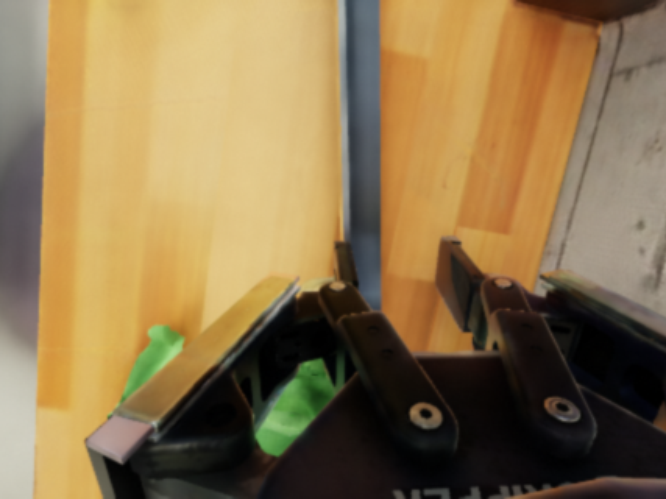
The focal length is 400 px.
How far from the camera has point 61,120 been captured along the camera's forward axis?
0.185 meters

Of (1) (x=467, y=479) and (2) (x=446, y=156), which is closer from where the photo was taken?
(1) (x=467, y=479)

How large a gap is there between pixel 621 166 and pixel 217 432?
0.185 meters

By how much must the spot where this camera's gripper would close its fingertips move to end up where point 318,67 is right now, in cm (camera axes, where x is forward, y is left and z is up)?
(1.5, 3.2, 8.8)

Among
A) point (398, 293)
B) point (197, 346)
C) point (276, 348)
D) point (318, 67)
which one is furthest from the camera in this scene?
point (398, 293)

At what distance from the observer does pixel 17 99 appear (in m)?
0.706

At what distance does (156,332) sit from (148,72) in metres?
0.116

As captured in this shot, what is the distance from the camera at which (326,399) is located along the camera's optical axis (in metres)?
0.203

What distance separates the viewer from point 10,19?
68.1 centimetres

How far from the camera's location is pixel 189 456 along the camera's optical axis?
0.073 meters

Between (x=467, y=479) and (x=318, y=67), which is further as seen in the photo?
(x=318, y=67)

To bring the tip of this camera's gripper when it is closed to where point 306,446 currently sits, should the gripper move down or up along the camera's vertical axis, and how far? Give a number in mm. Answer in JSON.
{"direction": "down", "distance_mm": 31}

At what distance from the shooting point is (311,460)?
0.071 meters

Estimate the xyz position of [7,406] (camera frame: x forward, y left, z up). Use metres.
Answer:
(0.817, 0.643, -0.310)

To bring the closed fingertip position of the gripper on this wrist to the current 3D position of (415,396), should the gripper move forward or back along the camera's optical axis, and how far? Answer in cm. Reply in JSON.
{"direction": "back", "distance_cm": 9.6}

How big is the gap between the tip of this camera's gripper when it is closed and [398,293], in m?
0.044

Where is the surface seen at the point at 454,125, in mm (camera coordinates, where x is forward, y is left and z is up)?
(194, -59, 60)

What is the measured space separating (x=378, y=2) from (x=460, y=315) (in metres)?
0.140

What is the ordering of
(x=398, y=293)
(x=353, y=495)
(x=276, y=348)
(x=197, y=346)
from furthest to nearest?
(x=398, y=293)
(x=276, y=348)
(x=197, y=346)
(x=353, y=495)

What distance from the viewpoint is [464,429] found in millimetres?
76

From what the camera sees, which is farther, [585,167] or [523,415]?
[585,167]

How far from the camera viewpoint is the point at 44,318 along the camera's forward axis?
8.01 inches

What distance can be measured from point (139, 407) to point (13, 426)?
1.018 metres

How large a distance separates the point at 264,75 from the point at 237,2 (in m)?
0.032

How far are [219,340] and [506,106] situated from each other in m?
0.175

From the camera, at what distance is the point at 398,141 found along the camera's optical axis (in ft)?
0.638

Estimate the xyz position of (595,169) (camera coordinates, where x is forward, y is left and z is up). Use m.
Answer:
(0.182, -0.121, 0.037)
